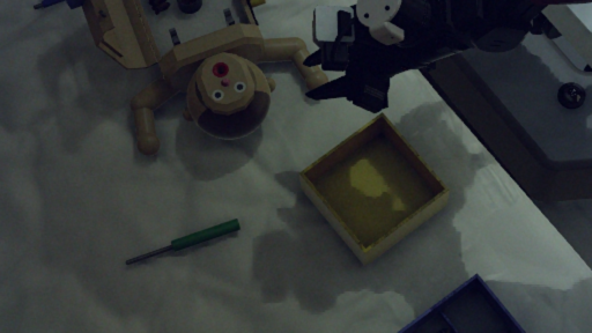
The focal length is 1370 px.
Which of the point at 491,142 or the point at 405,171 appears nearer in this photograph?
the point at 405,171

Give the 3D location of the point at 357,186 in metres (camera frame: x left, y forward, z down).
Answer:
(-0.076, 1.690, 0.025)

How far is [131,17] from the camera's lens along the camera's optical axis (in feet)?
5.707

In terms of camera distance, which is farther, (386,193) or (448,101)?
(448,101)

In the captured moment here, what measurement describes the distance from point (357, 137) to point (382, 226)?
0.369ft

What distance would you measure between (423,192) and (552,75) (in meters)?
0.501

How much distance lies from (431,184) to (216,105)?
27.8 centimetres

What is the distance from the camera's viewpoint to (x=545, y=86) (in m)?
2.086

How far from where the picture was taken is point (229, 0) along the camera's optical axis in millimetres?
1768

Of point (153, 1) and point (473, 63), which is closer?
point (153, 1)

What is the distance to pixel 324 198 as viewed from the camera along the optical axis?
1687 millimetres

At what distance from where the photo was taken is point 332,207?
1.682 meters

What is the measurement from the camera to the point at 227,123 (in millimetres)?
1651

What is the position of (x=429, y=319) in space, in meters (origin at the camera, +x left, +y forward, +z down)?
(-0.159, 1.628, 0.182)

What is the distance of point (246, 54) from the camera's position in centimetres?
171.5

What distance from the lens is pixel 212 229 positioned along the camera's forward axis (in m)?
1.671

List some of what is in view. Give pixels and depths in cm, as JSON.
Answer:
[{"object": "waste tub", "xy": [385, 177], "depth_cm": 169.2}]

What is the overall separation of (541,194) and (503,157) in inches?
3.45
